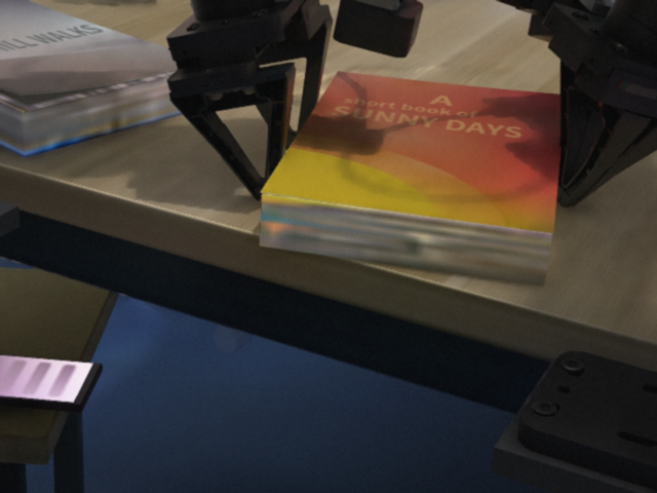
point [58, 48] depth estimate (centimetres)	85.8
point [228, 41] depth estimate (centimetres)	68.6
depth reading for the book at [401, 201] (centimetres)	66.3
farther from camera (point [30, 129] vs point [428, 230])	point [30, 129]
